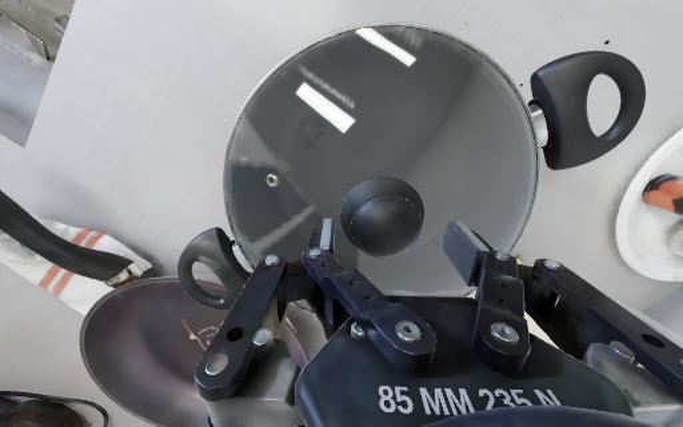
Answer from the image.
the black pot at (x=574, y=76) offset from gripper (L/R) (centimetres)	right 12.6
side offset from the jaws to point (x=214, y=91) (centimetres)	left 16.7
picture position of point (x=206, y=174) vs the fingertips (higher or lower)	higher
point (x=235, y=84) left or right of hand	left
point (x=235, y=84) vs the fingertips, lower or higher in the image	higher
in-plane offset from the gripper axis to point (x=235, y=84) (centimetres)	left 14.3, then up 9.1
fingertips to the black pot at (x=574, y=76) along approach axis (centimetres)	4.5
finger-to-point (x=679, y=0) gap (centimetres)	36.8
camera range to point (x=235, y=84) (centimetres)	27.8
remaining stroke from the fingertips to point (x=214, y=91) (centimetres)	15.8
